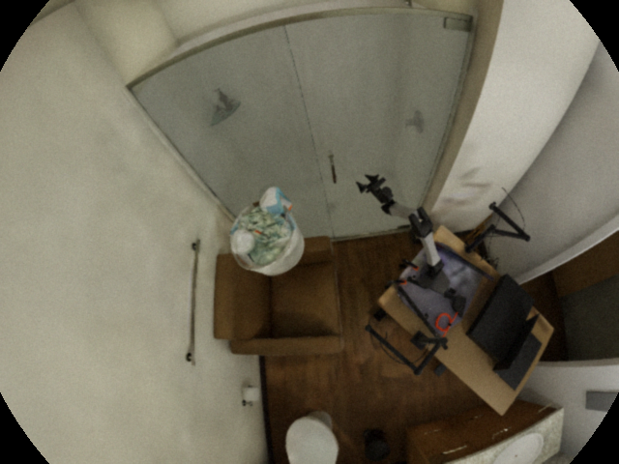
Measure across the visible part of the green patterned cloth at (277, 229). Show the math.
Actual span: about 21.8 cm
Edge pixels: (254, 238), (290, 225)
Span in pixels = sqrt((290 - 254)^2 + (238 - 225)^2) = 38 px
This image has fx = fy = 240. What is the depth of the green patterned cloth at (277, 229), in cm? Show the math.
Distance from the camera = focal length * actual span / span in pixels = 240 * 21.8 / 38 = 137.7 cm
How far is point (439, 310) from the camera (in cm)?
121.0
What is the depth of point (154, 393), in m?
0.695
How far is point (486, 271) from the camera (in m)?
1.239
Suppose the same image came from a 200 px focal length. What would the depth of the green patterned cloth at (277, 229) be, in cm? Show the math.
Distance from the camera = focal length * actual span / span in pixels = 200 * 21.8 / 38 = 114.7 cm
